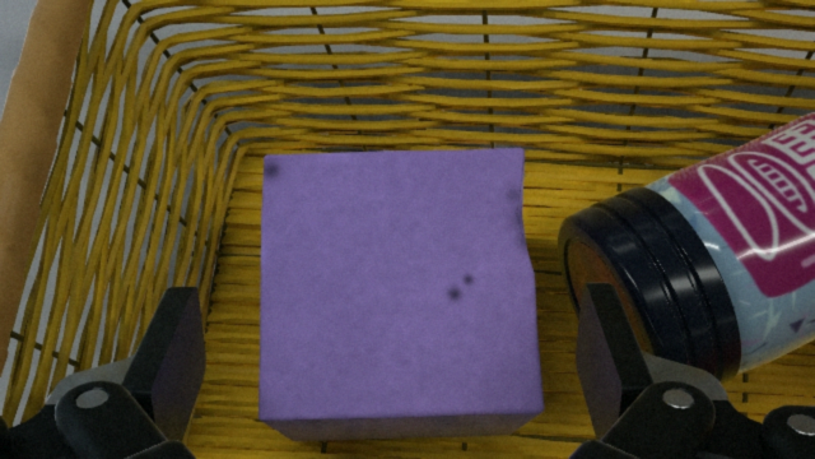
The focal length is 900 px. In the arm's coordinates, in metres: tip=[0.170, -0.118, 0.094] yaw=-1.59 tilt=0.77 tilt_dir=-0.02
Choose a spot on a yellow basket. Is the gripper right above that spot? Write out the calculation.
Yellow basket: at (33, 103)
Where the gripper would land: (393, 333)
Error right in the picture: about -0.077 m
Error up in the picture: about 0.037 m
Picture right, in the arm's axes = (cos(yaw), sin(yaw)) = (cos(-1.59), sin(-1.59)) = (-0.019, -1.000)
Picture up, in the arm's axes = (-sin(yaw), cos(yaw)) = (1.000, -0.019)
Move = error right * picture right + error up * picture up = -0.077 * (-0.019, -1.000) + 0.037 * (1.000, -0.019) = (0.038, 0.076) m
Goal = tip + move = (0.170, -0.118) + (0.038, 0.076) = (0.208, -0.042) m
Length of the move = sqrt(0.038^2 + 0.076^2) = 0.085 m
Lined up (within 0.02 m)? 0.085 >= 0.02, so no
